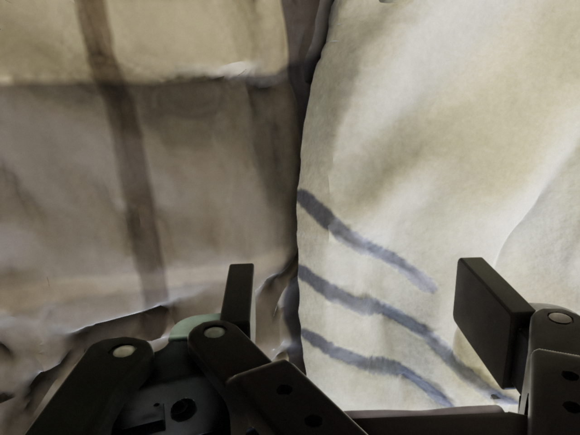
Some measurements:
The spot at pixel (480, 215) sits 8.3 inches from the camera.
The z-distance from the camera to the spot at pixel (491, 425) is 3.7 inches.
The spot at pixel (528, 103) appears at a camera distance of 8.3 inches.
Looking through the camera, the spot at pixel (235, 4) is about 7.8 inches away.
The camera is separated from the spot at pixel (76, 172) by 7.2 inches.
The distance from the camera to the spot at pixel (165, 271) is 8.1 inches.
